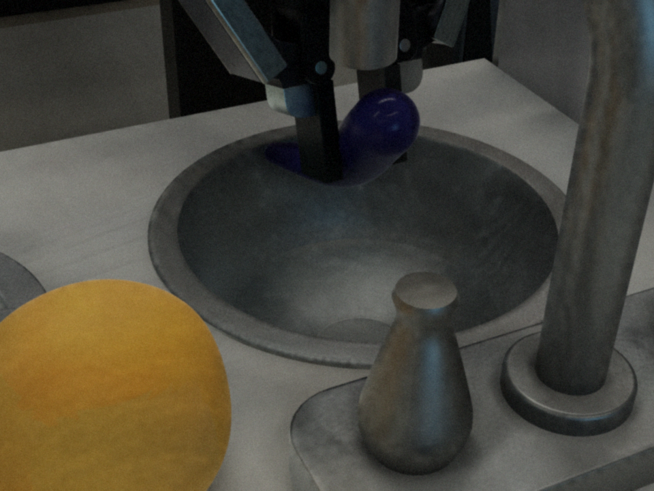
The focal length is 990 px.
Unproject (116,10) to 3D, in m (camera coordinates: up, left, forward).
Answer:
(0.409, 0.366, 1.732)

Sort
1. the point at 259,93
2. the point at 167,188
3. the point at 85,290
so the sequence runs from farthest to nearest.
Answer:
the point at 259,93, the point at 167,188, the point at 85,290

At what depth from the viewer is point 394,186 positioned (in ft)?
1.44

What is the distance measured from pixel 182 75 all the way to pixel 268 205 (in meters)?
0.40

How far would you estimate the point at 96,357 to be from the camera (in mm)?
219

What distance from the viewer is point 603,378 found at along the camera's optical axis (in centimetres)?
26.8

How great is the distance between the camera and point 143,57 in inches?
61.91

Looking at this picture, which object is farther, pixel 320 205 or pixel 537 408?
pixel 320 205

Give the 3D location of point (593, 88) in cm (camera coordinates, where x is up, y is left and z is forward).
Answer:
(3.5, -5.9, 22.1)

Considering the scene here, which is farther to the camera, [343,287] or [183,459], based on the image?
[343,287]

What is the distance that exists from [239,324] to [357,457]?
0.08m

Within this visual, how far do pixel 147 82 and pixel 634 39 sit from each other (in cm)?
134.9

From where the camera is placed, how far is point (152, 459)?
219mm

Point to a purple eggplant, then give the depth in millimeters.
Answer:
(361, 139), 344 millimeters

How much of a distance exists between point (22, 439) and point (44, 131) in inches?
47.72

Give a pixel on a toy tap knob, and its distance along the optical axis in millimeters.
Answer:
[432, 417], 240 millimeters

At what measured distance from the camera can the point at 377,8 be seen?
26.5cm

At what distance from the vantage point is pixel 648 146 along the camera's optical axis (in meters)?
0.22

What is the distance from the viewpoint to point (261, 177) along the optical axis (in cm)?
42.3
